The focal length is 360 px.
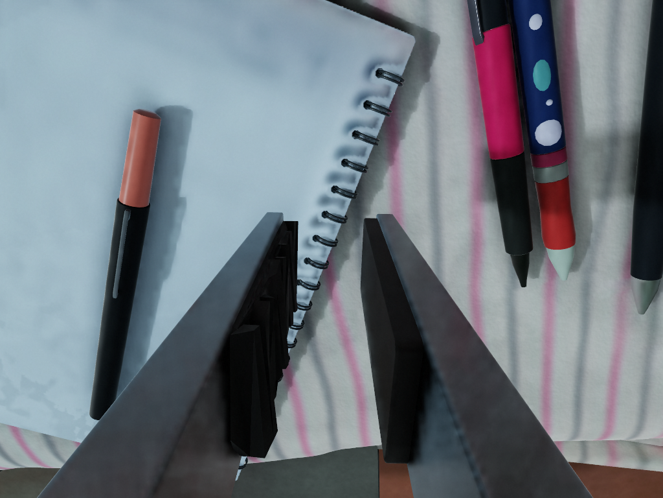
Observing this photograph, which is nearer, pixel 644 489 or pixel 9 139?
pixel 9 139

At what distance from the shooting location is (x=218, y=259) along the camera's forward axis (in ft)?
0.455

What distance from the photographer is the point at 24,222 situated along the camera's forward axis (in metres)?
0.134

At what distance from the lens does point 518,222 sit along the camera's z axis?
12.7 centimetres

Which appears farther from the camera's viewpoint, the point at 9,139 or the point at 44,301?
the point at 44,301

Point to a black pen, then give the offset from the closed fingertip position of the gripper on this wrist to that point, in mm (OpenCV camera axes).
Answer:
[109, 370], offset (-91, 49, 62)

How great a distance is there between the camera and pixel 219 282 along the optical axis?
0.051m

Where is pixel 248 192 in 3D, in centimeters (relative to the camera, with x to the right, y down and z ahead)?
(-3.0, -2.0, 12.9)

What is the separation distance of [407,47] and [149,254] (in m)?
0.116

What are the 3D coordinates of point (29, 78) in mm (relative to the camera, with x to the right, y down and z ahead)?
(-97, -55, 116)

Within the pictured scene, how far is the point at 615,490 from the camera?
857mm

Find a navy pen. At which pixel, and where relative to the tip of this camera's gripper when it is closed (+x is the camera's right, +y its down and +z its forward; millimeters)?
(550, 131), offset (70, -39, 28)

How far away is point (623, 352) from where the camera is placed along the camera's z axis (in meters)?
0.160

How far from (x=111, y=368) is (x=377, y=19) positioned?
16.5cm

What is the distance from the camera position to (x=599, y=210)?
0.136 metres

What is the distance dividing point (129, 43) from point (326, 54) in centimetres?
6.1

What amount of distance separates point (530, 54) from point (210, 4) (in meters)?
0.097

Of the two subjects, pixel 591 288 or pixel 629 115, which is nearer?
pixel 629 115

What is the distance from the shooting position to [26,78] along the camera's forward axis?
4.57 inches
